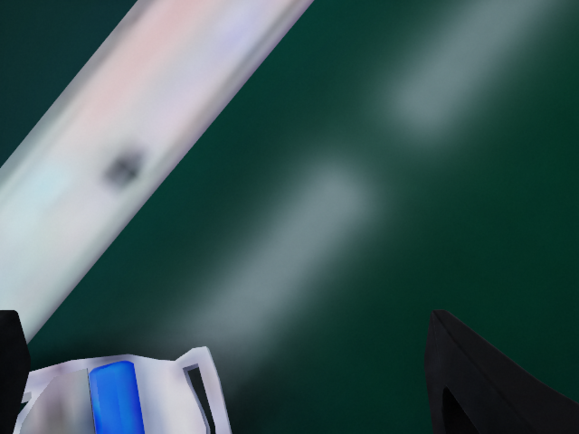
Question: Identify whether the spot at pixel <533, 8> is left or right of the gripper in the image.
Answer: right

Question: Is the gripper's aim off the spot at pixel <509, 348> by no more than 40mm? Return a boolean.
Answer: false

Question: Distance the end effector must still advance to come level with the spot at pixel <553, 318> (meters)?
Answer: 0.059m

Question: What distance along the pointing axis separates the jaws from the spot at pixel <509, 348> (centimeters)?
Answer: 5.4cm

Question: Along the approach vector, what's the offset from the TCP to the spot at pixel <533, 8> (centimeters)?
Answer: 10.2cm

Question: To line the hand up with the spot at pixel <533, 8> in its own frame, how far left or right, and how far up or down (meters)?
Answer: 0.086m right; 0.039m up

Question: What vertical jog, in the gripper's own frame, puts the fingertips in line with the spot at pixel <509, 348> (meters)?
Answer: 0.054m down

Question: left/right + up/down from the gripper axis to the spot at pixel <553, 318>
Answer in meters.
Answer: 0.094m right; 0.045m down

